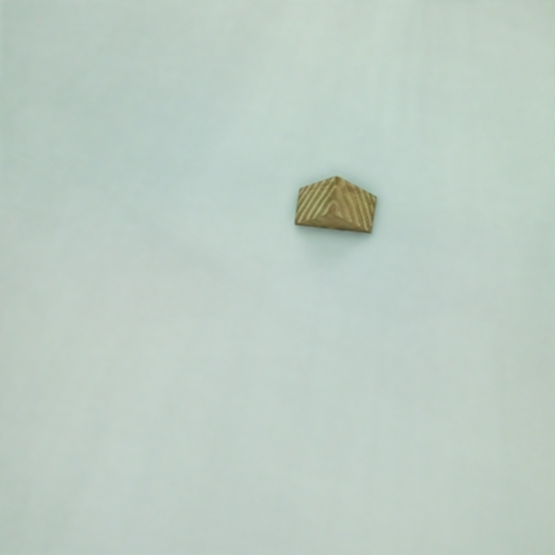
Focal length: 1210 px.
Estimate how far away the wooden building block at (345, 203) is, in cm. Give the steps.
Physical span ≈ 4.7 cm
Endpoints: (298, 198), (375, 207)
Span in pixels = √((375 - 298)² + (207 - 198)²) = 78 px
Distance from the camera = focal length × physical span / span in pixels = 1210 × 4.7 / 78 = 72.9 cm
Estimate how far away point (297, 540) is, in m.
0.667
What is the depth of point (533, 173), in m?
0.733
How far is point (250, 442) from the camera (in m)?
0.688
